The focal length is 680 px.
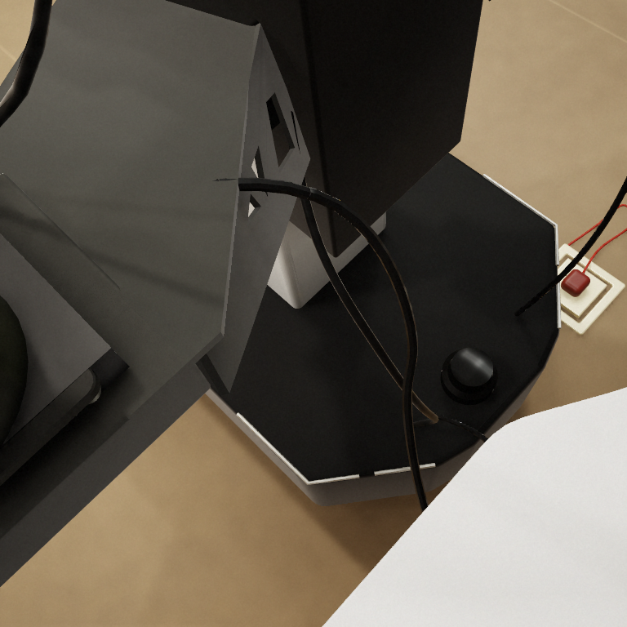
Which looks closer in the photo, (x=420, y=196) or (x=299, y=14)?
(x=299, y=14)

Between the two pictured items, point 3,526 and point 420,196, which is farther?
point 420,196

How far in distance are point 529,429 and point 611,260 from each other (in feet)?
3.02

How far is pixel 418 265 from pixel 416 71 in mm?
376

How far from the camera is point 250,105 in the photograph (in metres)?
0.32

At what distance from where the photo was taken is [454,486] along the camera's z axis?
209 mm

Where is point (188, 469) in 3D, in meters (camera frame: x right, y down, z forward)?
(-0.177, 0.221, 0.966)

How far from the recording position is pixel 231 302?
0.23m

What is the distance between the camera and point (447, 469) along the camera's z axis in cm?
78.1

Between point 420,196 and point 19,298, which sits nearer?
point 19,298

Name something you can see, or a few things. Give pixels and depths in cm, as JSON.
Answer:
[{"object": "black wire", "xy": [412, 355], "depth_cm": 33.4}]

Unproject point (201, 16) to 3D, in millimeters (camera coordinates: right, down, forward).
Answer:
(-63, -167, 384)

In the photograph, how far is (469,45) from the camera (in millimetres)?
503

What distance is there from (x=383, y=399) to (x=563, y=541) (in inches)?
22.09

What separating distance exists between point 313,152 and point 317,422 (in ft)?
1.24

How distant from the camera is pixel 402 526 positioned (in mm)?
907

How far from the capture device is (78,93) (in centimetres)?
29.7

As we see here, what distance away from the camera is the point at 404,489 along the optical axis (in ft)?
2.71
